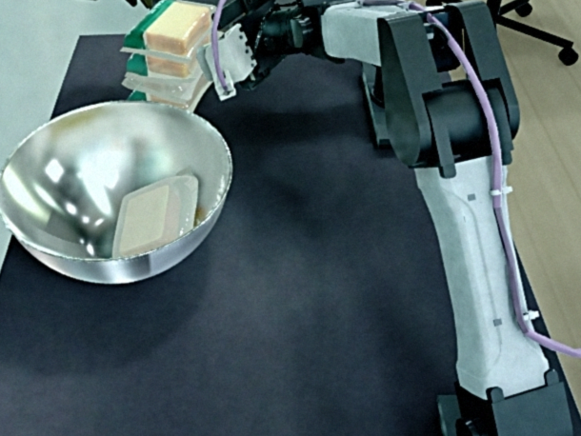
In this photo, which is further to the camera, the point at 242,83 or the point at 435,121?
the point at 242,83

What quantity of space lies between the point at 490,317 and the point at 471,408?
0.089m

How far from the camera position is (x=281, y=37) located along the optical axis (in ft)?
2.862

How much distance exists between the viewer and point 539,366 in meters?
0.605

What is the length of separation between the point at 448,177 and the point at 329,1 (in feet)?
1.130

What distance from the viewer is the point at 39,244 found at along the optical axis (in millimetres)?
859

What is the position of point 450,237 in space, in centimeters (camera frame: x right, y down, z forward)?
(13.3, 1.6, 60.4)

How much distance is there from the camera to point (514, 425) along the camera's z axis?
59.7 centimetres

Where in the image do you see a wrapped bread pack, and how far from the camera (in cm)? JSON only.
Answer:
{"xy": [182, 28], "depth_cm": 105.2}

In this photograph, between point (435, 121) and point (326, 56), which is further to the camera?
point (326, 56)

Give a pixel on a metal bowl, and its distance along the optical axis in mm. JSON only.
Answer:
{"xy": [75, 221], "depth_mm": 932}

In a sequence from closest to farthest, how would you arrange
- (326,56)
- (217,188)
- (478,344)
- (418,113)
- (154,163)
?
(418,113), (478,344), (326,56), (217,188), (154,163)

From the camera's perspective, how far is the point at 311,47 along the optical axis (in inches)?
31.46

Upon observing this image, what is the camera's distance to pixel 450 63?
61.8 centimetres

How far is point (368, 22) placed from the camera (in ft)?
2.176

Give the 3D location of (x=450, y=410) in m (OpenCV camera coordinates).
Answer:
(0.162, 0.195, 0.751)

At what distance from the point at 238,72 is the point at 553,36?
6.430ft

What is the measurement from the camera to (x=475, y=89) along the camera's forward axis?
0.577 m

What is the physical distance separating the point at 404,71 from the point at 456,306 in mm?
207
